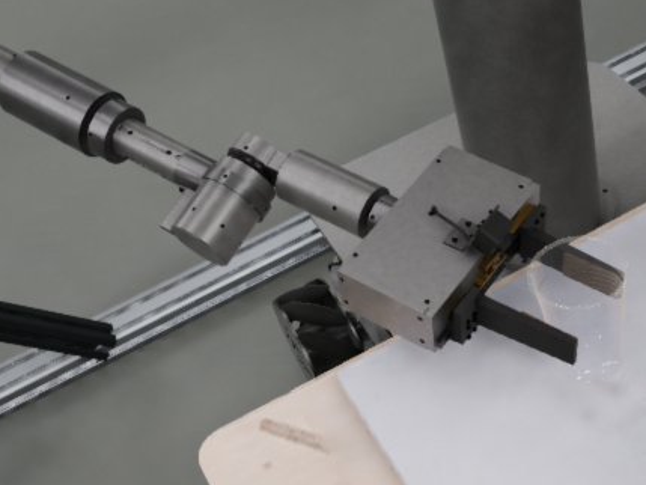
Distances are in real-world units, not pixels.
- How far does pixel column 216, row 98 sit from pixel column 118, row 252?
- Approx. 0.44 meters.
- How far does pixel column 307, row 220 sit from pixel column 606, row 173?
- Approx. 0.61 meters.
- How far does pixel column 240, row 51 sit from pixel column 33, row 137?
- Approx. 0.46 meters.
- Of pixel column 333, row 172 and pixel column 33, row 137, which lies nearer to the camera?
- Pixel column 333, row 172.
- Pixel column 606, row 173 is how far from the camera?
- Approx. 1.48 meters.
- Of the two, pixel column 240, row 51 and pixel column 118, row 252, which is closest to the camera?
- Pixel column 118, row 252.
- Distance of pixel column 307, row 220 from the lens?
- Approx. 1.95 meters.
